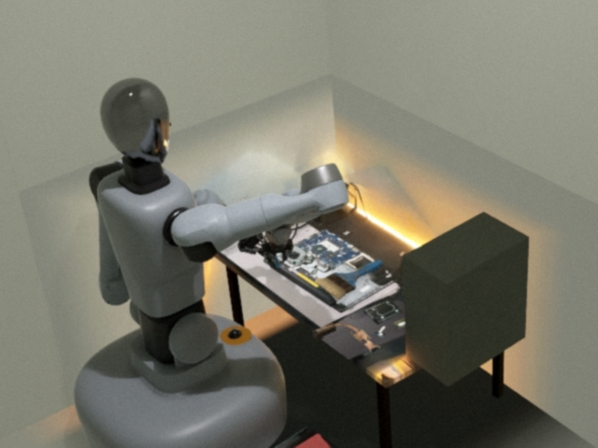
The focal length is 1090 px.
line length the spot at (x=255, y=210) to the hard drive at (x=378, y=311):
2.2 feet.
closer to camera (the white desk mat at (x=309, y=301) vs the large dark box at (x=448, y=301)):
The large dark box.
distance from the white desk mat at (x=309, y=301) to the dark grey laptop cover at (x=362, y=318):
0.6 feet.
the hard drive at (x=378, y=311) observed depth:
10.4 feet.
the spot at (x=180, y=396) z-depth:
10.0 feet.
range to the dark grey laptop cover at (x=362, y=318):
10.3 feet.
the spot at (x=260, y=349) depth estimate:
10.5 feet.
